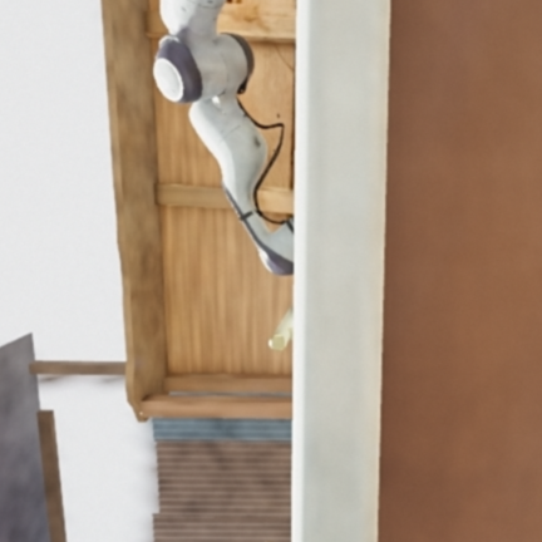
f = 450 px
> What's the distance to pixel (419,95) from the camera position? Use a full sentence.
The depth at pixel (419,95) is 4.4 inches.
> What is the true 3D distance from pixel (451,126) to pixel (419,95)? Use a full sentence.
Pixel (419,95) lies at a distance from pixel (451,126) of about 0.4 inches.
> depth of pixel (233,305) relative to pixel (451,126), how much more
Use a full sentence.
Along the optical axis, pixel (233,305) is offset behind pixel (451,126) by 49.0 inches.
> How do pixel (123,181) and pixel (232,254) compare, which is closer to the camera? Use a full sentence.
The nearer to the camera, of pixel (123,181) and pixel (232,254), is pixel (123,181).
